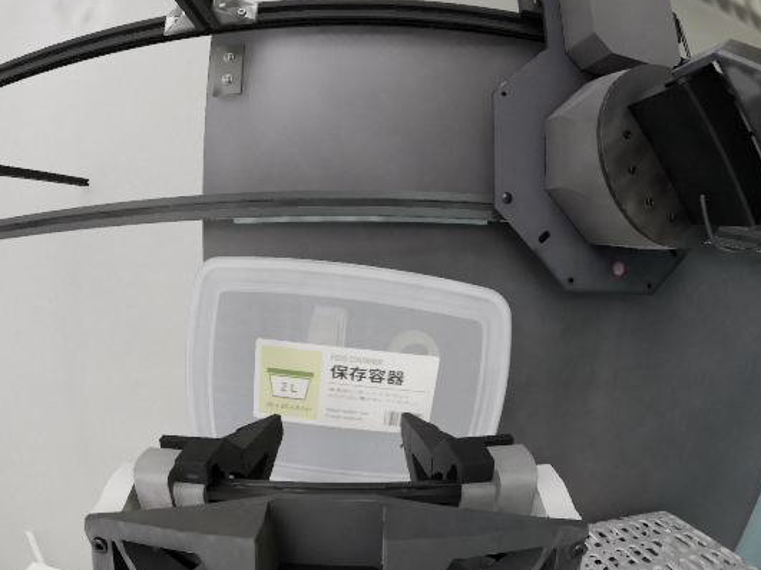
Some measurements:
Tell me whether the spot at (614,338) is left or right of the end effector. right
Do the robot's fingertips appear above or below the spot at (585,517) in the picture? above
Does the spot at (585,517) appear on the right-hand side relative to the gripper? yes
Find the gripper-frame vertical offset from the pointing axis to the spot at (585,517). 18.8 cm down
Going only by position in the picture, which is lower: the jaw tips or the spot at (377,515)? the spot at (377,515)
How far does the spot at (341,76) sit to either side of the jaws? 0.4 cm to the left
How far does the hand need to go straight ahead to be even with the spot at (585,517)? 13.9 cm
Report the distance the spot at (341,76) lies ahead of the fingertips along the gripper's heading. 14.6 cm
